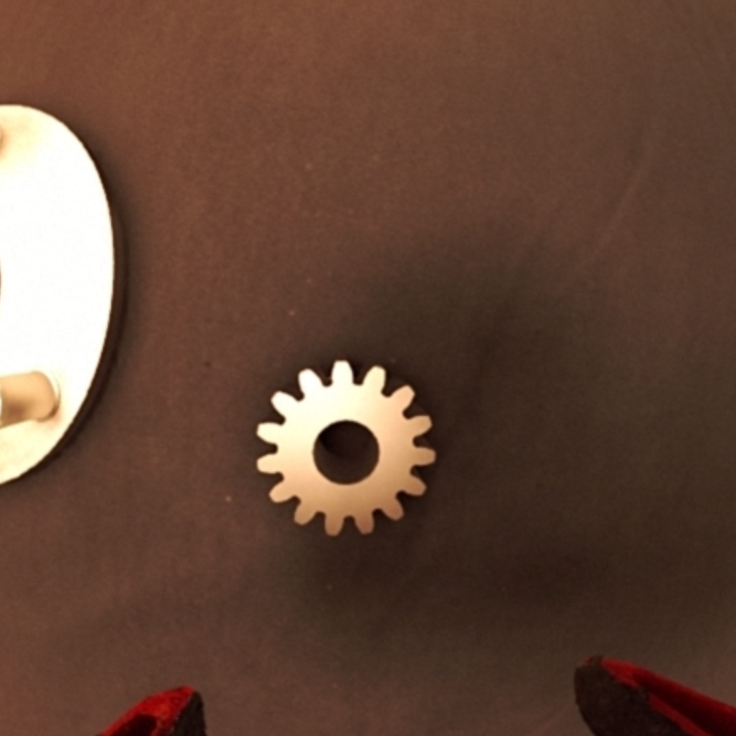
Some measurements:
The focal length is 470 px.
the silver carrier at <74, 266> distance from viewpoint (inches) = 5
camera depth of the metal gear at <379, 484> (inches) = 4
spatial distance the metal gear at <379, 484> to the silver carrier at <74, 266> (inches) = 4
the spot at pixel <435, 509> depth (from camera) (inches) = 5
